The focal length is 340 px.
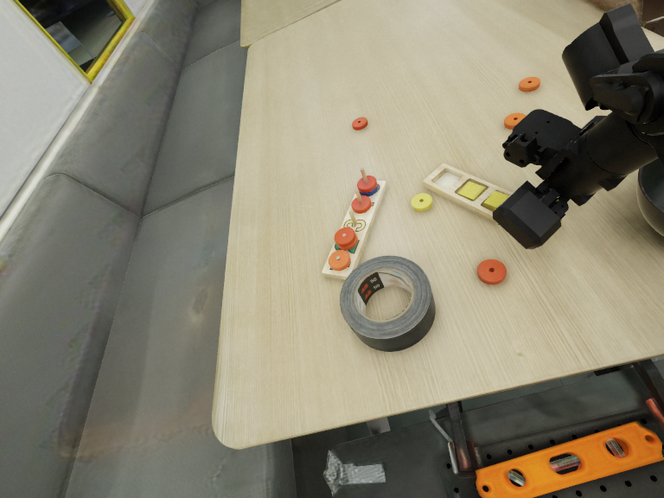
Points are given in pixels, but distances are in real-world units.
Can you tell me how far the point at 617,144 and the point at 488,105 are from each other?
1.434 feet

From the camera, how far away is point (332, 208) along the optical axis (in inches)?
26.17

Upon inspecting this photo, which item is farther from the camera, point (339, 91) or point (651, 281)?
point (339, 91)

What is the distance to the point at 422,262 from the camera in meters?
0.53

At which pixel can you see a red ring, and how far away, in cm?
(499, 266), 46.6 cm

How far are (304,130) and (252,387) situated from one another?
630 mm

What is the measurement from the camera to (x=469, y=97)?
0.72 m

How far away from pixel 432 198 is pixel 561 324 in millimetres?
276

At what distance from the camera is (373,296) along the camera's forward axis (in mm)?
519

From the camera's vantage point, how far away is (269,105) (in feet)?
3.35

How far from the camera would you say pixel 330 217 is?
0.65 meters

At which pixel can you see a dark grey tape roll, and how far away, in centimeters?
(407,324), 42.4 centimeters

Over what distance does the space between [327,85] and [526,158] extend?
0.74 metres

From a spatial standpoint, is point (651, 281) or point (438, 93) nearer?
point (651, 281)

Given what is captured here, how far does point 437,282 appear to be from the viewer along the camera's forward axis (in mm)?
496

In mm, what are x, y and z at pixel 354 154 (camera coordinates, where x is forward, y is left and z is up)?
(740, -50, 207)

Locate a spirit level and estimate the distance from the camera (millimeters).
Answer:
(591, 445), 380 millimeters

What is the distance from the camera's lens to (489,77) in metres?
0.73

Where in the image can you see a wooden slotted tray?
(443, 180)

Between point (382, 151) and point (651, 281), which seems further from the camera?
point (382, 151)

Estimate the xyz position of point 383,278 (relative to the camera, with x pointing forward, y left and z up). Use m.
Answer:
(0.502, -0.076, -0.044)
